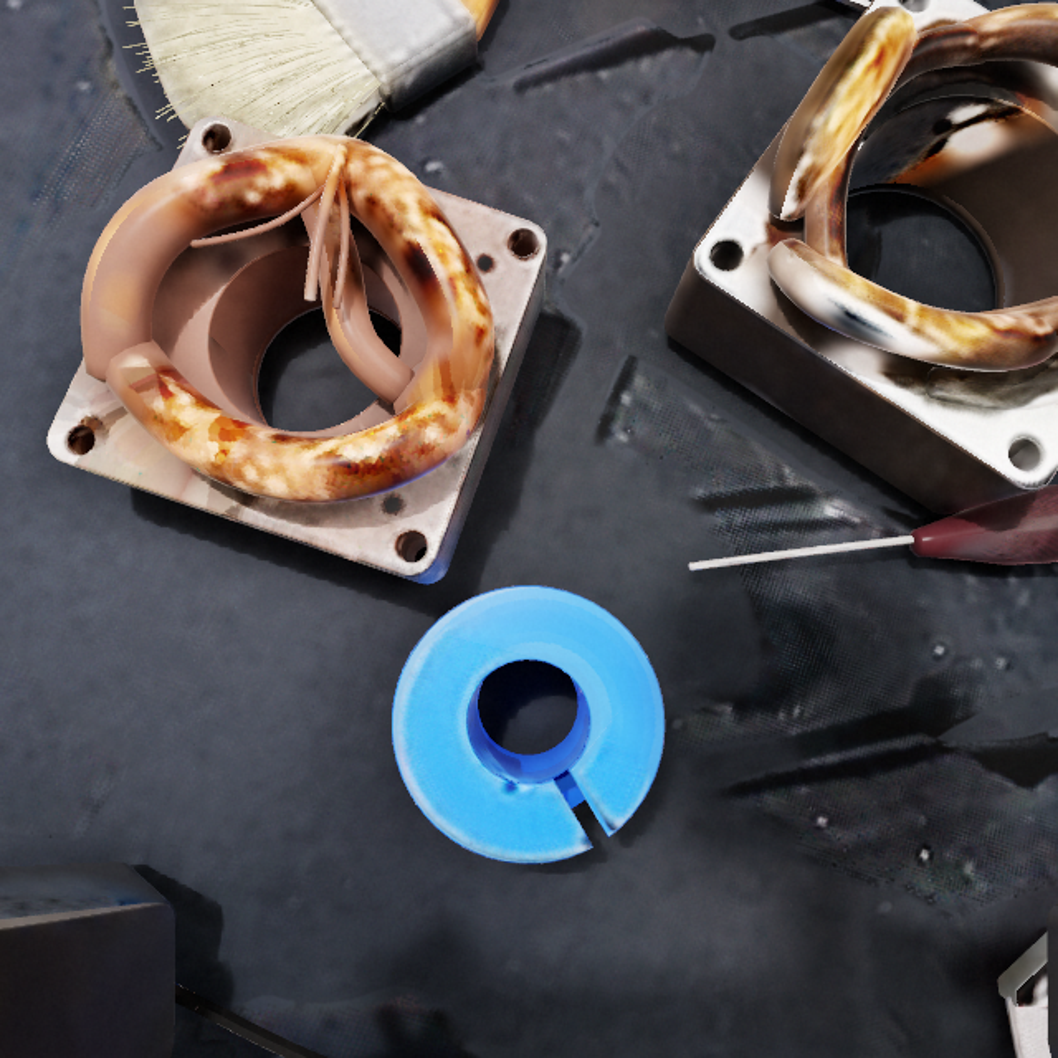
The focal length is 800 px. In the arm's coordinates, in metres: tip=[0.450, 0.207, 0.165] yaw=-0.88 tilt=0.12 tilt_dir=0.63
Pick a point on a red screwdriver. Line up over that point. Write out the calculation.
Red screwdriver: at (1034, 531)
Where the gripper would land: (567, 805)
Error right in the image ≈ 0.101 m
Error up in the image ≈ 0.051 m
Image right, in the arm's axes = (cos(yaw), sin(yaw)) = (cos(-0.88), sin(-0.88)) = (0.637, -0.771)
Image up, in the arm's axes = (-sin(yaw), cos(yaw)) = (0.771, 0.637)
Move = error right · image right + error up · image up = 0.101 · (0.637, -0.771) + 0.051 · (0.771, 0.637) = (0.104, -0.045) m
Target = tip + move = (0.450, 0.207) + (0.104, -0.045) = (0.554, 0.162) m
Length of the move = √(0.104² + (-0.045)²) = 0.113 m
Lined up already (within 0.02 m)? 0.113 ≥ 0.02, so no
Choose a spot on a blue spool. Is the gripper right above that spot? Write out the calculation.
Blue spool: at (615, 781)
Where the gripper would land: (567, 805)
Error right in the image ≈ 0.009 m
Error up in the image ≈ 0.004 m
Image right, in the arm's axes = (cos(yaw), sin(yaw)) = (cos(-0.88), sin(-0.88)) = (0.637, -0.771)
Image up, in the arm's axes = (-sin(yaw), cos(yaw)) = (0.771, 0.637)
Move = error right · image right + error up · image up = 0.009 · (0.637, -0.771) + 0.004 · (0.771, 0.637) = (0.009, -0.004) m
Target = tip + move = (0.450, 0.207) + (0.009, -0.004) = (0.459, 0.203) m
Length of the move = √(0.009² + (-0.004)²) = 0.010 m
Lined up (within 0.02 m)? 0.010 < 0.02, so yes
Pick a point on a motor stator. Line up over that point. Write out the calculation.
Motor stator: at (189, 424)
Where the gripper would land: (567, 805)
Error right in the image ≈ -0.065 m
Error up in the image ≈ 0.067 m
Image right, in the arm's axes = (cos(yaw), sin(yaw)) = (cos(-0.88), sin(-0.88)) = (0.637, -0.771)
Image up, in the arm's axes = (-sin(yaw), cos(yaw)) = (0.771, 0.637)
Move = error right · image right + error up · image up = -0.065 · (0.637, -0.771) + 0.067 · (0.771, 0.637) = (0.010, 0.093) m
Target = tip + move = (0.450, 0.207) + (0.010, 0.093) = (0.460, 0.300) m
Length of the move = √(0.010² + 0.093²) = 0.094 m
Lined up already (within 0.02 m)? 0.094 ≥ 0.02, so no
